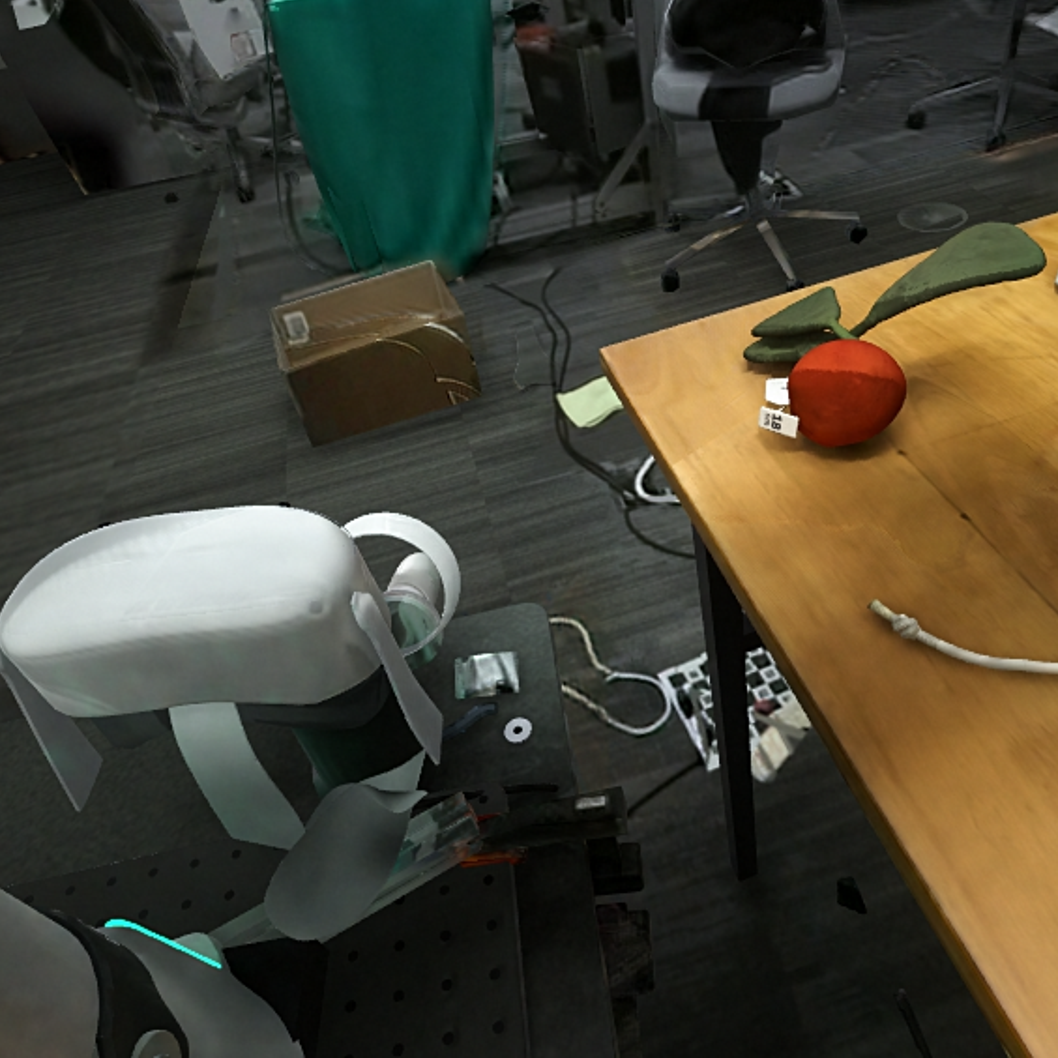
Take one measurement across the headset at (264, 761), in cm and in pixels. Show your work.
True span ≈ 22.3 cm
Edges: (127, 520), (353, 919)
Span in the image = √((353 − 127)² + (919 − 520)²) = 459 px
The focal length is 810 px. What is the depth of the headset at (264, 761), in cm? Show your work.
Distance from the camera = focal length × true span / span in the image = 810 × 22.3 / 459 = 39.4 cm
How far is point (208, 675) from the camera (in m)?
0.38
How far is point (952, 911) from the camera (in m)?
0.34
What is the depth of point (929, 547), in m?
0.48
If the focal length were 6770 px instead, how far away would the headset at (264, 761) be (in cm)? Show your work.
Distance from the camera = focal length × true span / span in the image = 6770 × 22.3 / 459 = 328.9 cm
